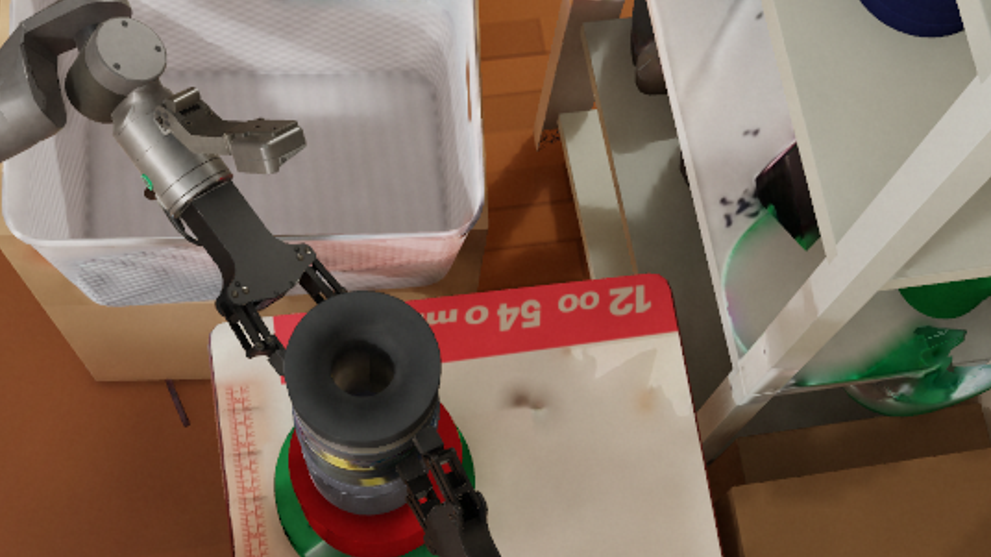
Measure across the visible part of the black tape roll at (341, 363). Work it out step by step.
Actual size ≈ 10.9 cm
Edge pixels: (287, 388), (439, 388)
Size in pixels = 439 - 287 = 152 px
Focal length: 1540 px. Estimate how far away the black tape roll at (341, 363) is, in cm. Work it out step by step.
Distance = focal length · actual size / size in pixels = 1540 · 10.9 / 152 = 110.4 cm
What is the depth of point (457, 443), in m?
1.544
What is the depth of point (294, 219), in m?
1.869
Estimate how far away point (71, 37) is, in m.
1.200
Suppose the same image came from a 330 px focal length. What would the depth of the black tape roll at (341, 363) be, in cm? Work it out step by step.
Distance = focal length · actual size / size in pixels = 330 · 10.9 / 152 = 23.7 cm
